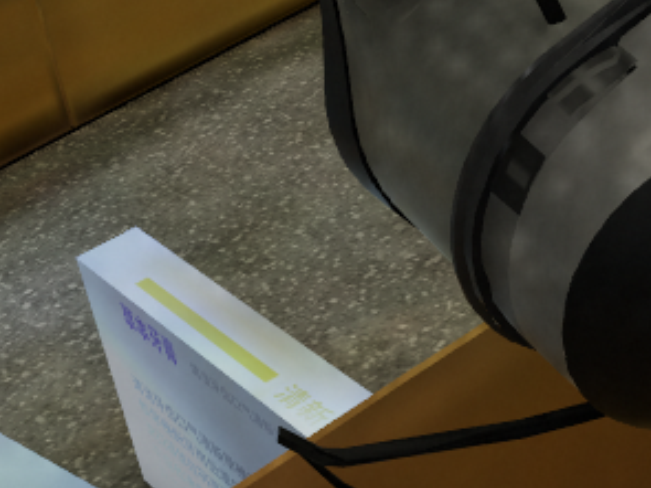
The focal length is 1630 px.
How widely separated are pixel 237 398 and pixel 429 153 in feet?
1.162

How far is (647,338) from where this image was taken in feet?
1.275

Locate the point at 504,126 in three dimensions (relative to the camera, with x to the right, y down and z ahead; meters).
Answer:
(0.045, -0.029, 0.416)

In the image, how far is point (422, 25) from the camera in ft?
1.504

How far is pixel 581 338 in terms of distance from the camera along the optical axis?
1.298 feet

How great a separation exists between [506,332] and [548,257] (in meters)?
0.052

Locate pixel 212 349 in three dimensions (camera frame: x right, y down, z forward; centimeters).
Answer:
(-5.5, 5.2, 79.5)

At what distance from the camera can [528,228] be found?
405 mm

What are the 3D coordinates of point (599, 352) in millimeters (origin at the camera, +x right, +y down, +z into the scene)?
(66, 26, 395)

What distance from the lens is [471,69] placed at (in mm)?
438

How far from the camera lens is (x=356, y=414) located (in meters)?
0.562

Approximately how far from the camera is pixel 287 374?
76.9 cm

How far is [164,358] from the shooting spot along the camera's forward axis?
0.841 meters

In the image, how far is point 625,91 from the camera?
39.9cm
